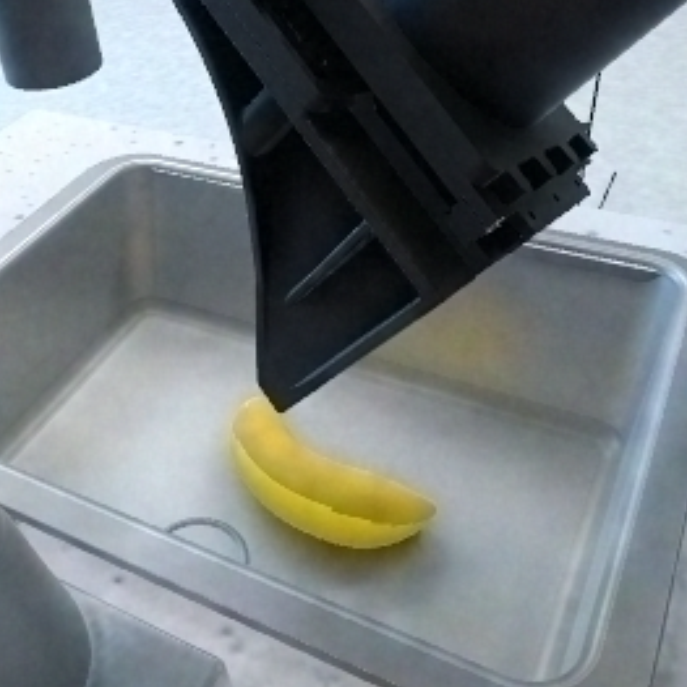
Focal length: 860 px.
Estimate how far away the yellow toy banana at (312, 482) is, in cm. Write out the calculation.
Real size ≈ 7.2 cm
Edges: (230, 431), (402, 538)
Apparent size = √((402 - 230)² + (538 - 431)²) = 203 px
Depth = focal length × real size / apparent size = 860 × 7.2 / 203 = 30.5 cm
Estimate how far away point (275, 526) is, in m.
0.310
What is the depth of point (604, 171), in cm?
143.6
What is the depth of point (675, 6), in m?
0.182
